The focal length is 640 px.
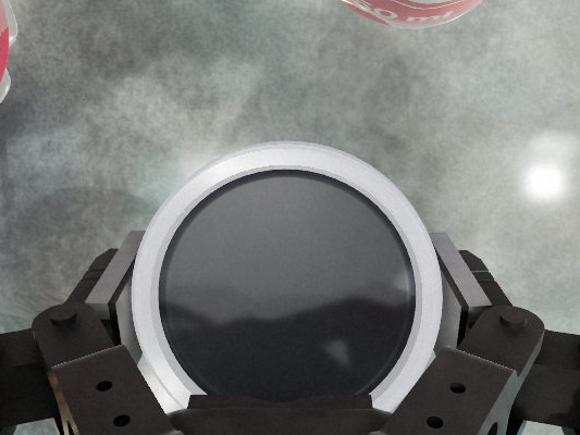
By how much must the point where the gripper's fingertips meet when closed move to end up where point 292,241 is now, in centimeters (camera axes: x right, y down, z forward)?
(0.1, -0.6, -2.9)

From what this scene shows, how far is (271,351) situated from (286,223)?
30 millimetres

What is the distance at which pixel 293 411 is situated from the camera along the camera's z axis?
105 millimetres

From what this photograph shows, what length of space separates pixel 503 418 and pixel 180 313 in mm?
74

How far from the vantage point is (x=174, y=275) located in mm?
146

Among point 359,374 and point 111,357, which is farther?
point 359,374

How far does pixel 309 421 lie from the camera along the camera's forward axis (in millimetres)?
103

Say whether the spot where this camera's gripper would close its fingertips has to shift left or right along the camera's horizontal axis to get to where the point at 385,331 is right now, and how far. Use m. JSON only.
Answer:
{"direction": "right", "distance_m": 0.022}

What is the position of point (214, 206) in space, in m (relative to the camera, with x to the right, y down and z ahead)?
(-0.017, -0.003, 0.144)

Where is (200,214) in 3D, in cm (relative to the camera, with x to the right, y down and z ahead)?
(-2.0, -0.1, 14.4)

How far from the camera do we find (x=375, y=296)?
0.14m

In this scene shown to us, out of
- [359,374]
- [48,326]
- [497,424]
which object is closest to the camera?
[497,424]

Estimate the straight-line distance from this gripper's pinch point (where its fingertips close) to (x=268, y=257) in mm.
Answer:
29

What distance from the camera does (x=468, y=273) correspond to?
14.3 cm

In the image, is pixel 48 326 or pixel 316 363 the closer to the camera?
pixel 48 326

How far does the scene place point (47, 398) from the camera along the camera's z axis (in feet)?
0.42

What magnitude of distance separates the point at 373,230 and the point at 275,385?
4.2 cm

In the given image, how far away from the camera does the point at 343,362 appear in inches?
5.76

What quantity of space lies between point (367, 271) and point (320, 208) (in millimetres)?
18

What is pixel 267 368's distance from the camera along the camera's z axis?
14.7 centimetres

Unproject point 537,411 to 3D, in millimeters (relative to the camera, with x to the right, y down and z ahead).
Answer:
(49, 38, 125)

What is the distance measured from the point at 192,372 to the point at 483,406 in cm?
7.3

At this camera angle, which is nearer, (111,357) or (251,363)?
(111,357)

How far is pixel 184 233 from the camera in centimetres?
14.5

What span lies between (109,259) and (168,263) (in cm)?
2.2

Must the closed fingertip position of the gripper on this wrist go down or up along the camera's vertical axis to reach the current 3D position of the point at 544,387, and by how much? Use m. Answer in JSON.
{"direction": "down", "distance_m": 0.022}

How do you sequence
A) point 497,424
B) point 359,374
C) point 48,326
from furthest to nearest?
point 359,374 → point 48,326 → point 497,424
